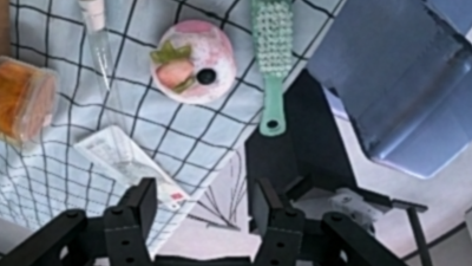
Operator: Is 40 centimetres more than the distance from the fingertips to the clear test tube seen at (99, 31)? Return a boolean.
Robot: True
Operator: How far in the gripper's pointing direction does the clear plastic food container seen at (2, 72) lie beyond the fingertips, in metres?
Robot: 0.068
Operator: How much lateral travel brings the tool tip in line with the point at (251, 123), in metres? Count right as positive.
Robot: +0.049
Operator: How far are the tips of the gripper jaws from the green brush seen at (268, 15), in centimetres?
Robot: 13.6
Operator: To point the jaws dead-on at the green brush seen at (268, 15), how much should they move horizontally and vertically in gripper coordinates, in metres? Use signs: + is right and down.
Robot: +0.046, -0.108
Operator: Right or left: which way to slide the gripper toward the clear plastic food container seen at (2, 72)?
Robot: left
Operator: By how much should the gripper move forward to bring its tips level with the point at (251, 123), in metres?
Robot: 0.158
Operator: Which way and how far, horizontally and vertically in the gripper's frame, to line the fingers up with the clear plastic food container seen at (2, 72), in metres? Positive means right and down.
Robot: -0.182, -0.073
